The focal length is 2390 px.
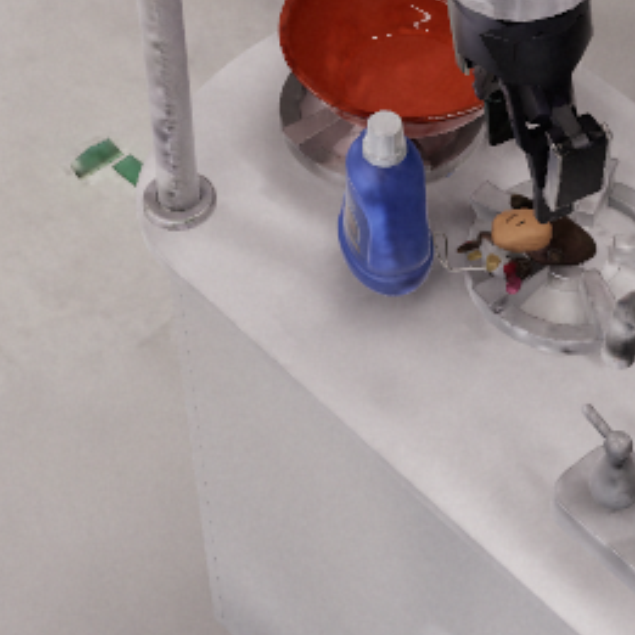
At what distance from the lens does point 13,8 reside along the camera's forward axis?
7.237ft

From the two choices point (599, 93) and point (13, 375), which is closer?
point (599, 93)

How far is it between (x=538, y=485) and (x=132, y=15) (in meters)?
0.975

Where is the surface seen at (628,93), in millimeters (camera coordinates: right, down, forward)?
(277, -199, 2112)

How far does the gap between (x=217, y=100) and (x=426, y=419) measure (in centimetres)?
28.3

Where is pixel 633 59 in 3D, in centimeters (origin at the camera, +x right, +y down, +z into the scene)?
(28.4, -23.2, 213.7)

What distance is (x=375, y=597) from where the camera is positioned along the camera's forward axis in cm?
151.0

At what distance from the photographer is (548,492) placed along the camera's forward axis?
1339 mm

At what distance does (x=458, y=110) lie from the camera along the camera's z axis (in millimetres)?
1413

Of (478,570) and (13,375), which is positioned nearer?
(478,570)

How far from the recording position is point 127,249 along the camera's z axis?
2.023 meters

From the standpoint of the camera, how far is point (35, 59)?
85.22 inches

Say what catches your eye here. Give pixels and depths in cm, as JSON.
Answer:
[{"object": "blue bottle", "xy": [375, 232], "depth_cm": 137.6}, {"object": "faucet spout", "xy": [624, 339], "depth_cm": 125.5}]

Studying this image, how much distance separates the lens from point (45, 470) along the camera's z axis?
188.7 cm

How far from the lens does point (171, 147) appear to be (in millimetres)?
1422

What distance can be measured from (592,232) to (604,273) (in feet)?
0.104

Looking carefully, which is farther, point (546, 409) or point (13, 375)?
point (13, 375)

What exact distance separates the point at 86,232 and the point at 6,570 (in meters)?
0.338
